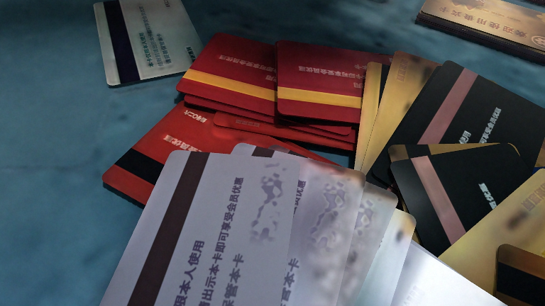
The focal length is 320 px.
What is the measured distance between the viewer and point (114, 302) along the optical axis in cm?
9.7

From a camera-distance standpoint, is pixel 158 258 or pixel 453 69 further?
pixel 453 69

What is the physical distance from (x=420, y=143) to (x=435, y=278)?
0.06 m

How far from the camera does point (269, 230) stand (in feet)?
0.35

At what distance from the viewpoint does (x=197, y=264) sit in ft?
0.34

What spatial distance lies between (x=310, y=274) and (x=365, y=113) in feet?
0.26

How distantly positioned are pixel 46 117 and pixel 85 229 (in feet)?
0.21

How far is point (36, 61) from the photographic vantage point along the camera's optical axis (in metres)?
0.17

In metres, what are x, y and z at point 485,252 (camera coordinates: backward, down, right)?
(-0.108, 0.034, 0.072)

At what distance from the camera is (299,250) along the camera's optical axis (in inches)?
4.09

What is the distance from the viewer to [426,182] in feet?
0.40

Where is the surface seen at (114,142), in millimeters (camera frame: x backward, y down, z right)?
(-141, -5, -69)

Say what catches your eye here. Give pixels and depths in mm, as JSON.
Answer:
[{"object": "card", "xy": [228, 121], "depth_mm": 147}]

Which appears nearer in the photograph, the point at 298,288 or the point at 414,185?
the point at 298,288

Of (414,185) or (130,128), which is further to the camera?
(130,128)

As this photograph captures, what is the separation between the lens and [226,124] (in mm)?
146

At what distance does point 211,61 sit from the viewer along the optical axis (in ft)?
0.55

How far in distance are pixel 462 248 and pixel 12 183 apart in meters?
0.17
